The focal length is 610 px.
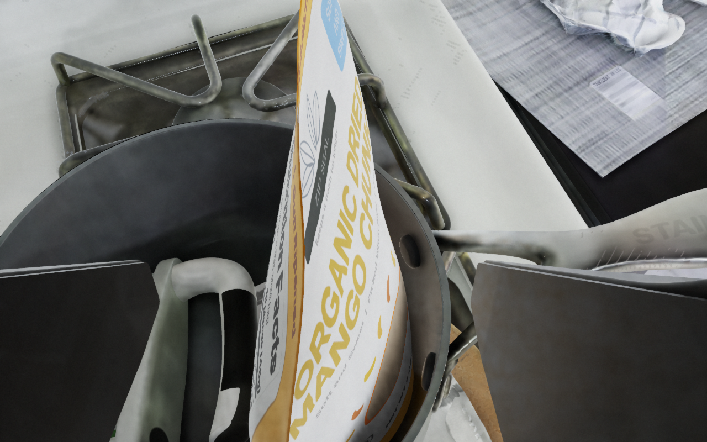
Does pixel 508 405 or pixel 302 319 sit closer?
pixel 508 405

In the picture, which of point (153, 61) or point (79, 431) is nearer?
point (79, 431)

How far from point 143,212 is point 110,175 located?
0.031 metres

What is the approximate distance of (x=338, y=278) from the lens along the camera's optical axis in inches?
5.62

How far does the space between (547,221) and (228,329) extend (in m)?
0.205

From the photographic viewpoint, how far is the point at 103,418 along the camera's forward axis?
9.7 cm

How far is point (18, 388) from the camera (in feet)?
0.241

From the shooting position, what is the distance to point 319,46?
142 mm

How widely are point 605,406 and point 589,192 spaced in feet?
1.843

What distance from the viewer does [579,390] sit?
0.068 m

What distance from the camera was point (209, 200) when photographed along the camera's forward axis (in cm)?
29.0

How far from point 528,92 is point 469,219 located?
0.309m

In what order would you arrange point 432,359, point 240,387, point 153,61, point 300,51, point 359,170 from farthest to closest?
point 153,61 > point 240,387 > point 432,359 > point 359,170 > point 300,51

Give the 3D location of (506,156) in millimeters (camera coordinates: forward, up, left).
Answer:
(386, 41, -98)

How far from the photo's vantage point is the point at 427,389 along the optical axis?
0.208 metres

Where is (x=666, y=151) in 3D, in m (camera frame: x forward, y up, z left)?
(0.598, 0.069, -0.309)

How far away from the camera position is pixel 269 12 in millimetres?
477
